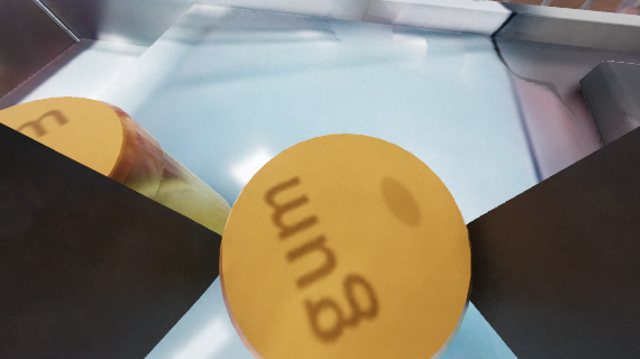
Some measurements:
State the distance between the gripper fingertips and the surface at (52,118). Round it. 11 cm
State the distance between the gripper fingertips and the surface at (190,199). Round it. 7 cm
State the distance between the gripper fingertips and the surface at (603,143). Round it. 24 cm
